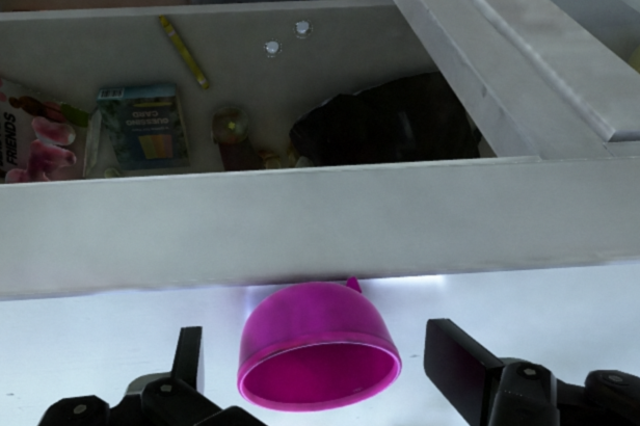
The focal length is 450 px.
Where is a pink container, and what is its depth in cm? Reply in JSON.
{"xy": [310, 368], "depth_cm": 19.2}
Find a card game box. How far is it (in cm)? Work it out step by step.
Pixel: (130, 114)
Edge pixels: (140, 85), (146, 169)
Size in the image = √((146 - 140)² + (169 - 85)²) = 84 px
Real size ≈ 10.3 cm
Distance = focal length × real size / size in the image = 450 × 10.3 / 84 = 55.2 cm
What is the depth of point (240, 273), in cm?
17.3
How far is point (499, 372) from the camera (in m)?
0.13
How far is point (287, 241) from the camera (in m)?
0.18
